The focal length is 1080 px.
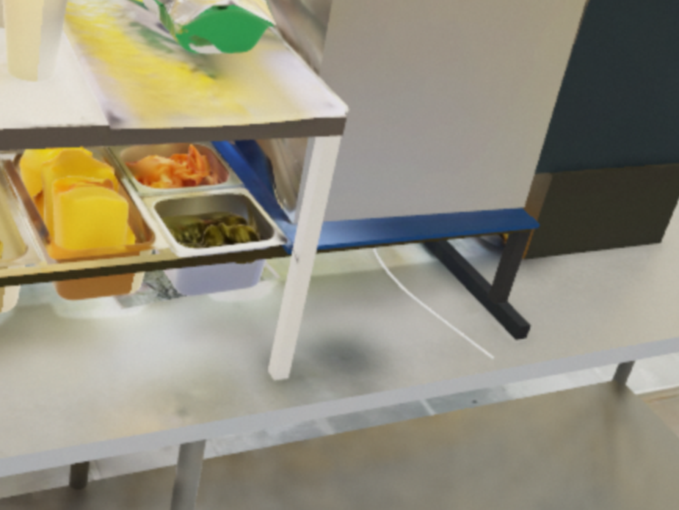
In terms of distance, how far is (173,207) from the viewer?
67.47 inches

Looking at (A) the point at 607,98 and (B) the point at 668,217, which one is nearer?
(A) the point at 607,98

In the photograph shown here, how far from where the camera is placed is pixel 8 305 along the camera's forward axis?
1527 mm

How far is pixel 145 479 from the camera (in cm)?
242.8

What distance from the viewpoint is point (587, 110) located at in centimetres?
203.8

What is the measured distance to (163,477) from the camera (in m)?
2.443

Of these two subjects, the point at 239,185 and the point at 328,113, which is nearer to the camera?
the point at 328,113

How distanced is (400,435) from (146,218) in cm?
128.9

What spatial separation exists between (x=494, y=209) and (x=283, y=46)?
1.570ft

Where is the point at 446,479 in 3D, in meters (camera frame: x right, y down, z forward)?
(0.258, 0.542, 2.627)

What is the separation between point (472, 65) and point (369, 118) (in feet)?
0.600

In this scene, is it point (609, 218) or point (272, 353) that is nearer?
point (272, 353)

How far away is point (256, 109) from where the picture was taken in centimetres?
141.9

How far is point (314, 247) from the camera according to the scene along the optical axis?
5.225ft

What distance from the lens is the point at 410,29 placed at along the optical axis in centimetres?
158.5

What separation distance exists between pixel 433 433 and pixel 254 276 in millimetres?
1213

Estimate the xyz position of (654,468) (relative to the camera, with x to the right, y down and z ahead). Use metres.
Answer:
(0.814, 0.551, 2.820)
